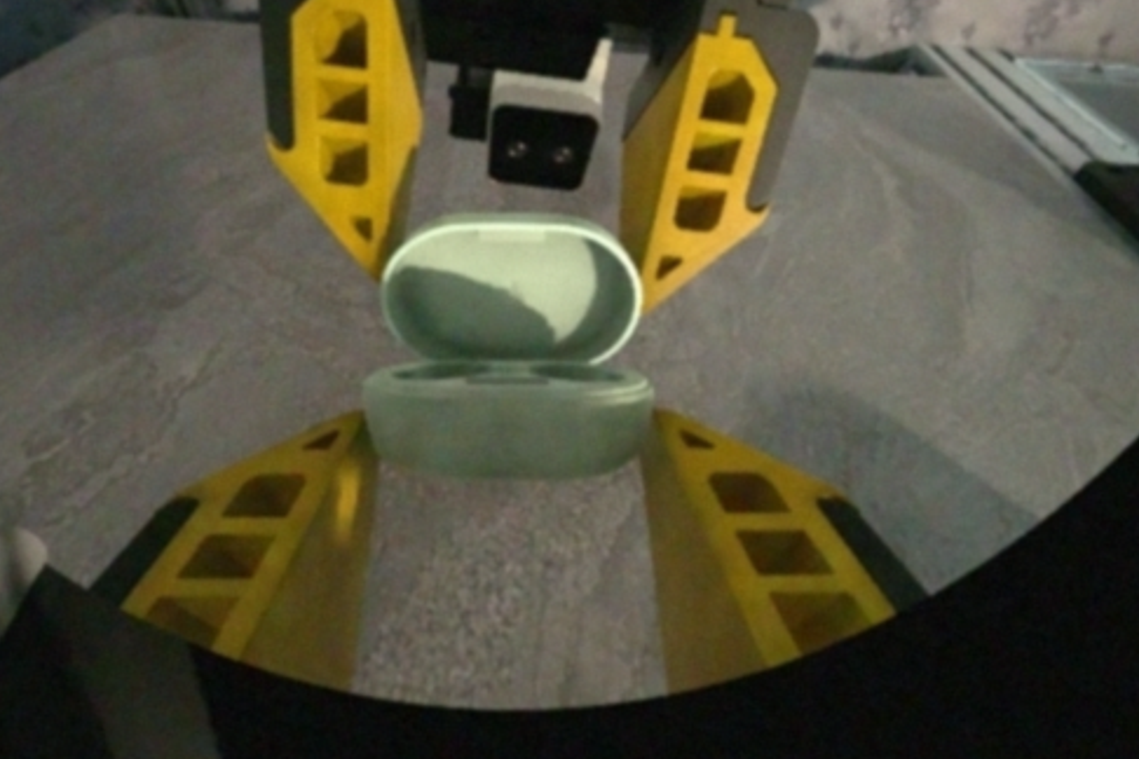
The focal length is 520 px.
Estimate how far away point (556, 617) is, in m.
0.156
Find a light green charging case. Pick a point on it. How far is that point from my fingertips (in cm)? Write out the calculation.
Where the fingertips would meet: at (508, 422), depth ≈ 11.4 cm
Light green charging case: at (469, 293), depth ≈ 12.8 cm
Forward = object depth - fingertip depth = 12.8 - 11.4 = 1.4 cm
Right of the fingertips ≈ -1.0 cm
Down from the fingertips ≈ -2.9 cm
Total distance = sqrt(forward^2 + right^2 + down^2) = sqrt(1.4^2 + (-1.0)^2 + (-2.9)^2) = 3.4 cm
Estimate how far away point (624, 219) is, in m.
0.143
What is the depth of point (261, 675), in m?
0.014
